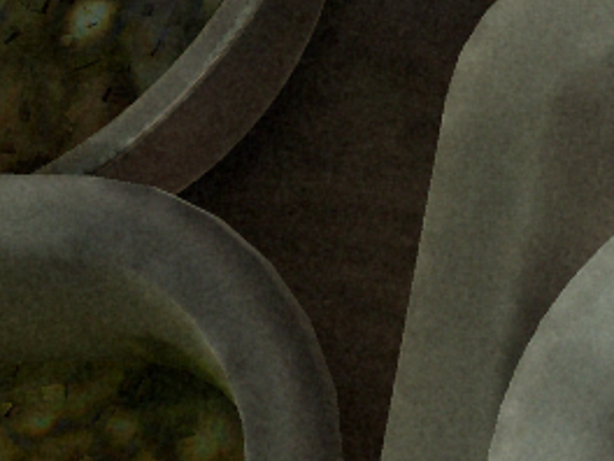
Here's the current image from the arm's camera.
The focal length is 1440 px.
What is the distance between the camera and the point at <87, 445>?
~0.26 m.

closest to cam between the point at <601, 222> and the point at <175, 71>?
The point at <601, 222>.

Is the point at <129, 331> nearer the camera than the point at <433, 108> is?
Yes.

From the camera, how far is the point at <219, 26>?
~0.25 m.

How far does the point at <1, 329> lie from the point of view of this shot?
~0.26 m.

How far does the point at <1, 329> sit from the point at <601, 222>?
~0.11 m.

